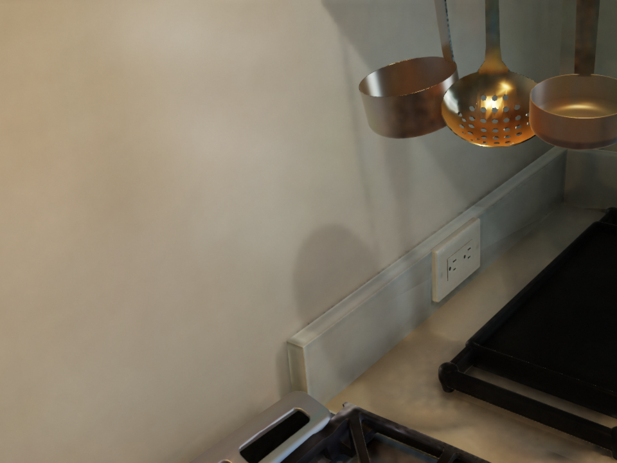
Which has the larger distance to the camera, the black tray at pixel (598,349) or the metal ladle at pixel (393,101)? The black tray.
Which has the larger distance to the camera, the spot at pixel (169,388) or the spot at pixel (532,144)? The spot at pixel (532,144).
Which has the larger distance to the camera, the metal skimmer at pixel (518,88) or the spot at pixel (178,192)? The spot at pixel (178,192).
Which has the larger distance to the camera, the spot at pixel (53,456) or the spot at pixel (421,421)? The spot at pixel (421,421).
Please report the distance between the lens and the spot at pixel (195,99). Approximately 68.2 centimetres.
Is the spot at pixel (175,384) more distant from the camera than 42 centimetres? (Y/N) Y.
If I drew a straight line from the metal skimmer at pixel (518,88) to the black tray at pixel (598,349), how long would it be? Approximately 45.7 centimetres.
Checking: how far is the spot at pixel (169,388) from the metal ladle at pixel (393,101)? Approximately 35.4 centimetres.
